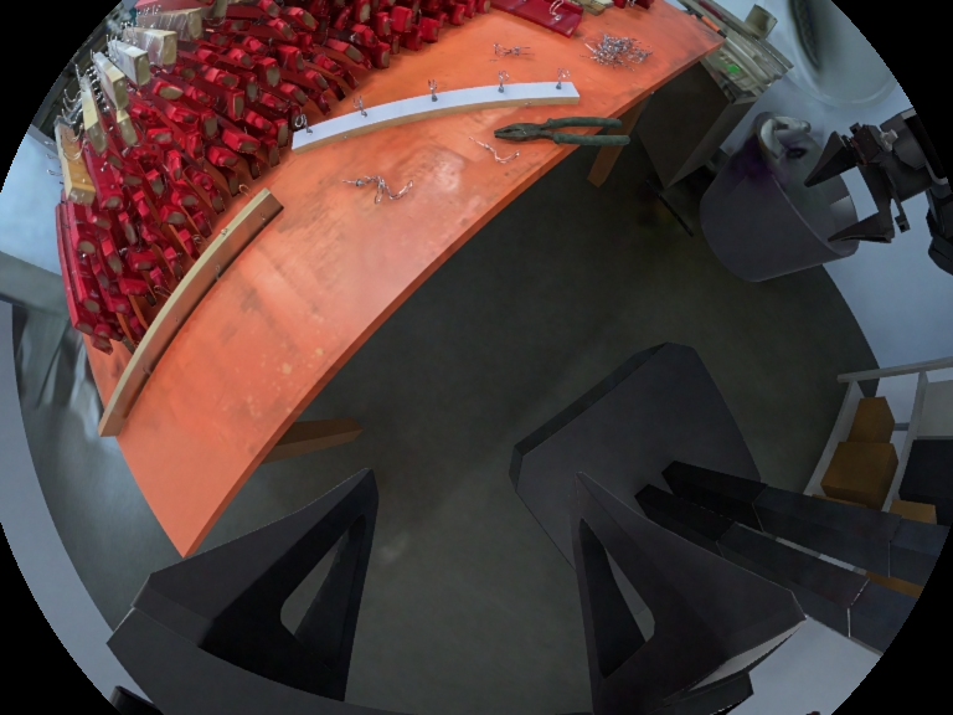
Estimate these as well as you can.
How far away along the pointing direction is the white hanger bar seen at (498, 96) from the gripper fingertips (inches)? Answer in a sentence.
In the gripper's forward direction, the gap from the tips to the white hanger bar seen at (498, 96) measures 14.6 inches.
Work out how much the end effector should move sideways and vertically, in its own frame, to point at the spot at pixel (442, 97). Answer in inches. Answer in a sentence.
Move the gripper 1.9 inches to the left and 9.6 inches up.
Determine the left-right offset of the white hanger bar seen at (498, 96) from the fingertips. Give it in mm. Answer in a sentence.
The lateral shift required before the jaws line up with the white hanger bar seen at (498, 96) is 22 millimetres to the right.
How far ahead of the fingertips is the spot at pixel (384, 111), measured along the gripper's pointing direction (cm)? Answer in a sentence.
Along the gripper's pointing direction, the spot at pixel (384, 111) lies ahead of the fingertips by 36.0 centimetres.
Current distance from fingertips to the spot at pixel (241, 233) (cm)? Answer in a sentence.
The Euclidean distance from the gripper fingertips to the spot at pixel (241, 233) is 39.2 centimetres.
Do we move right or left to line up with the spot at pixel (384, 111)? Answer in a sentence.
To reach the spot at pixel (384, 111), the hand has to go left.
